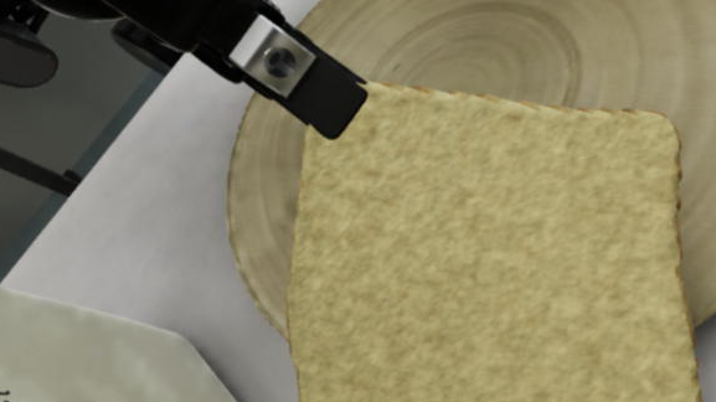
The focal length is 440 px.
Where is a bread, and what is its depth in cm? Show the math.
Pixel: (511, 315)
Opposite edges: (285, 292), (686, 292)
Apparent span = 686 − 285 = 401 px
Actual span ≈ 10.5 cm
Distance from the camera = focal length × actual span ÷ apparent span = 440 × 10.5 ÷ 401 = 11.5 cm
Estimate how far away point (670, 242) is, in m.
0.11
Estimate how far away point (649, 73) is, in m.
0.19
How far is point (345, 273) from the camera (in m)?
0.12
